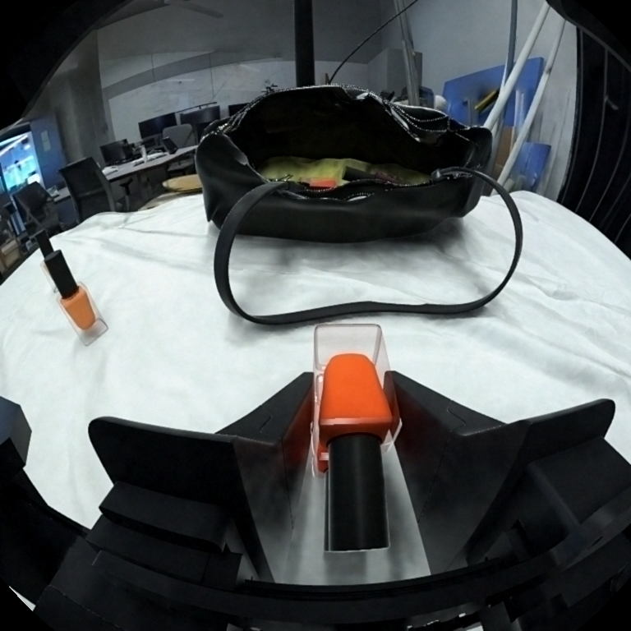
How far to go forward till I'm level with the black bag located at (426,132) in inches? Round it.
7 in
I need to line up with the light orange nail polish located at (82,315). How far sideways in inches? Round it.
left by 8 in
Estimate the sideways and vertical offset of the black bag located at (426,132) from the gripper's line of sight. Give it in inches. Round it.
right by 4 in; up by 7 in
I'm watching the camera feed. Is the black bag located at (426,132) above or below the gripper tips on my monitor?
above
